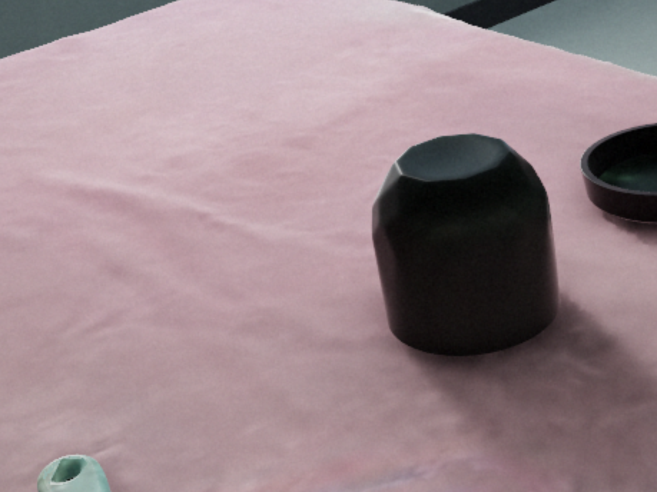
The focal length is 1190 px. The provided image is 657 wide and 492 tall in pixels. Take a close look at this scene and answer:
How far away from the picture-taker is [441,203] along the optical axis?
0.452 m

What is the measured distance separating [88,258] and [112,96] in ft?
0.831

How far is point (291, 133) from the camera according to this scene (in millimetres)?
717

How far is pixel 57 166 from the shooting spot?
2.424 ft

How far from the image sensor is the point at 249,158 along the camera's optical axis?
27.32 inches

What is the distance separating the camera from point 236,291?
1.819 feet

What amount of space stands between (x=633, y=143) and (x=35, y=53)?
0.552m

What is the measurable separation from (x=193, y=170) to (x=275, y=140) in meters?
0.054

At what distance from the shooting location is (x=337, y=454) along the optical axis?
0.432m

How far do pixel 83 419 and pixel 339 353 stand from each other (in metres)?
0.107

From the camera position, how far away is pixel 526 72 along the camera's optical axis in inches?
29.23

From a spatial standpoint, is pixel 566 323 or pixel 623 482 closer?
pixel 623 482

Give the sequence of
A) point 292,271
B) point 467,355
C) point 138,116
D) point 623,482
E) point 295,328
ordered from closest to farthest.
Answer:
point 623,482 < point 467,355 < point 295,328 < point 292,271 < point 138,116

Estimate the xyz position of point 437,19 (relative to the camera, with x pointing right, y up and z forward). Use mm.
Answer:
(80, 166, 867)

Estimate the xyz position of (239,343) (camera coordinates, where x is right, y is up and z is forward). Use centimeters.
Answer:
(-3.8, -4.2, 51.2)

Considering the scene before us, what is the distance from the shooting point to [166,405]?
1.573 feet
